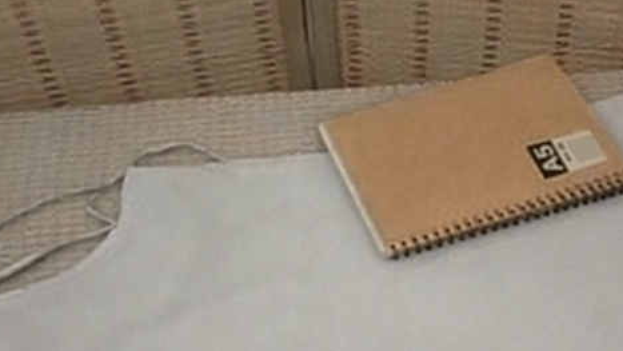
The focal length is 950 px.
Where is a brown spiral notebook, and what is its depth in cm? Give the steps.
Location: (475, 155)
Opposite edges: (350, 193), (598, 120)
Size in the image = √((598 − 350)² + (193 − 120)²) = 259 px
Actual size ≈ 21.2 cm
Depth = focal length × actual size ÷ size in the image = 950 × 21.2 ÷ 259 = 77.8 cm
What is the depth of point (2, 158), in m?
0.75
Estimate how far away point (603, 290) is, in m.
0.68
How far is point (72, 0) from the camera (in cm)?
81.1
